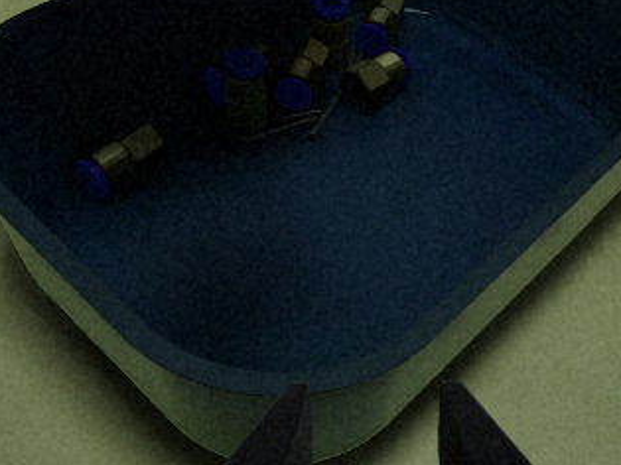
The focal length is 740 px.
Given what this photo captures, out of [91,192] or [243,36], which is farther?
[243,36]

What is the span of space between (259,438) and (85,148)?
0.213 m

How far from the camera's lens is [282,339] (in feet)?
0.798

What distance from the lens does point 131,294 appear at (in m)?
0.253

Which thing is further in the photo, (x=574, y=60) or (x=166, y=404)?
(x=574, y=60)

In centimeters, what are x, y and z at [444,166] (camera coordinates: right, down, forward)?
(5.4, -2.6, 29.4)

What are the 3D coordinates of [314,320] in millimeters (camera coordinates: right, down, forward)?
(2, 29, 248)

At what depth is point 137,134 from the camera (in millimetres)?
274

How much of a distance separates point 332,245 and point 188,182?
6.1cm

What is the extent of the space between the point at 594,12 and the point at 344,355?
0.590ft

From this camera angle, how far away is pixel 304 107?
0.305 meters

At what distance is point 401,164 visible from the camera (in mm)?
294

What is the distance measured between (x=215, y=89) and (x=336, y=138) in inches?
2.10

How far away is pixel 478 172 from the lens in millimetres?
293

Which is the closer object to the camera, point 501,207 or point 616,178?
point 616,178

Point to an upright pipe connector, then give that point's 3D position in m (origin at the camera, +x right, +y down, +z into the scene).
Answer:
(326,28), at (0.007, -0.084, 0.309)

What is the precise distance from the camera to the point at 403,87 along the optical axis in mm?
323

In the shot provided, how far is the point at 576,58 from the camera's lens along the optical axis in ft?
1.036
